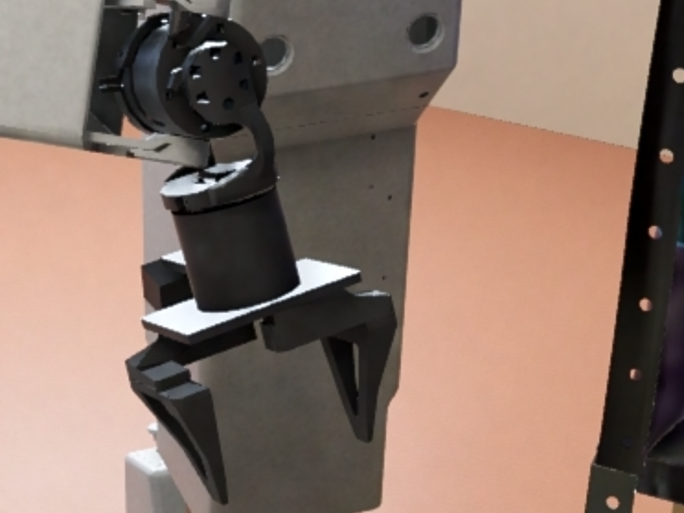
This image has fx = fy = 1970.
Q1. Okay, the surface at 449,45 versus the surface at 335,313: which one's closer to the camera?
A1. The surface at 335,313

Q2. Okay, the surface at 182,247 versus the surface at 350,208: which one's closer to the camera?
A2. The surface at 182,247

Q3. Okay, the surface at 355,181 versus the surface at 72,116: which one's closer to the camera?
A3. The surface at 72,116

Q4. From where this photo was taken, how far away is the surface at 195,254 (meters)?
A4. 1.018 meters

